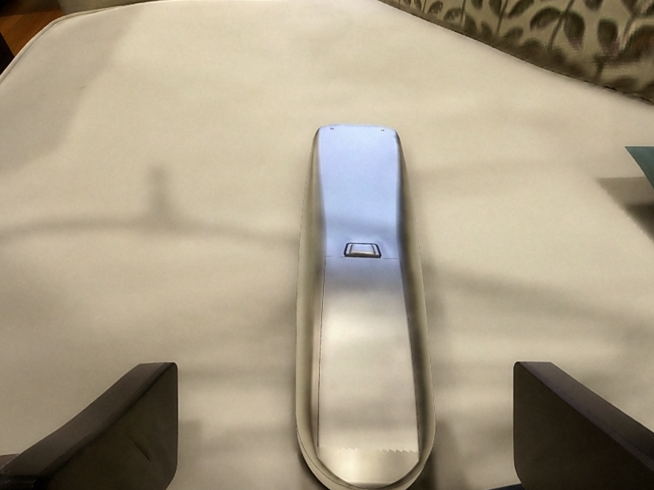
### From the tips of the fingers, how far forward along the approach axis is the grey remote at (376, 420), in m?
About 0.015 meters along the axis.

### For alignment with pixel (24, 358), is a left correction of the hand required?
Yes.

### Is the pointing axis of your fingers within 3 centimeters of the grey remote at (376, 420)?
Yes.

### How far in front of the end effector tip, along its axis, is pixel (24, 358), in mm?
I'd say 53 millimeters.

